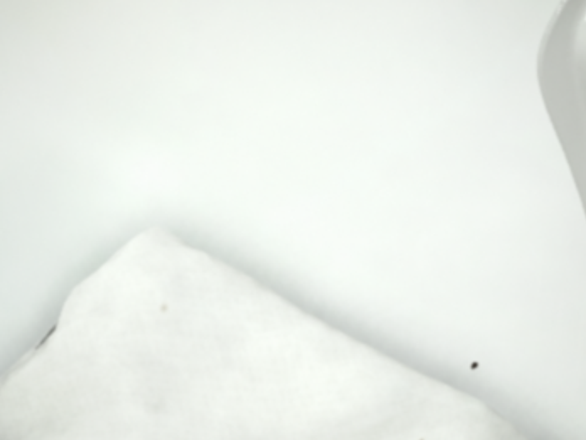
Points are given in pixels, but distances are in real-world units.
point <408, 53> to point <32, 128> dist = 10.2 cm
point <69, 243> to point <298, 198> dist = 6.1 cm
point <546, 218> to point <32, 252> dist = 13.4 cm
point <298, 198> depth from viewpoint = 63.8 cm
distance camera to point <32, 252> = 65.4 cm
